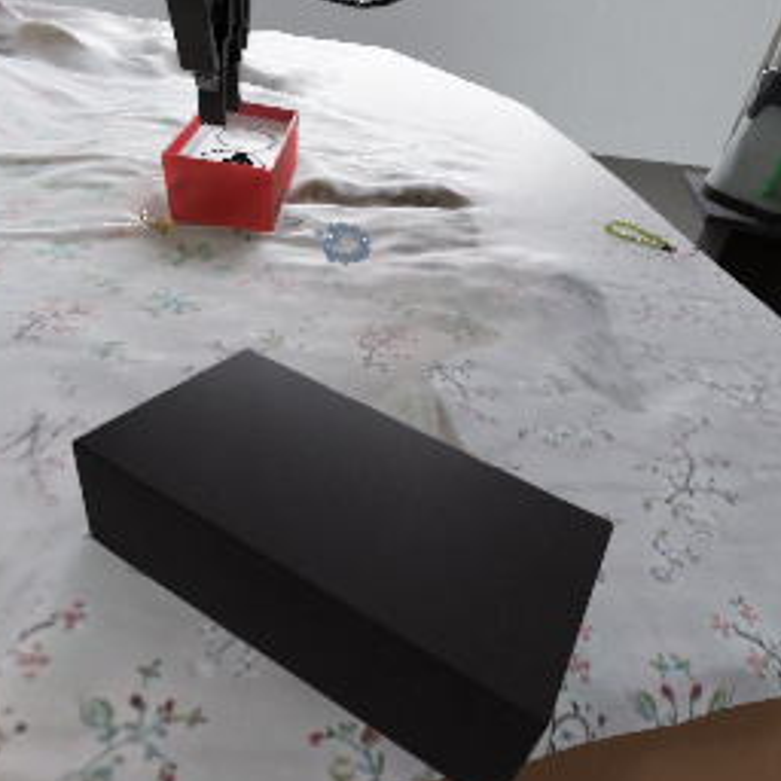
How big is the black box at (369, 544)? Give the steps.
True span ≈ 18.2 cm
Edge pixels: (153, 400), (564, 674)
Span in the image = √((564 − 153)² + (674 − 400)²) = 494 px
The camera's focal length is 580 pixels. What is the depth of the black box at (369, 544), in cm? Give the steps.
Depth = focal length × true span ÷ span in the image = 580 × 18.2 ÷ 494 = 21.4 cm
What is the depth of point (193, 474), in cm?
20.7
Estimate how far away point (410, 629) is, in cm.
17.4
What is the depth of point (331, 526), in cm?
20.0
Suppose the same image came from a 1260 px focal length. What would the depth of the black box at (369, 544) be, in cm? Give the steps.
Depth = focal length × true span ÷ span in the image = 1260 × 18.2 ÷ 494 = 46.4 cm
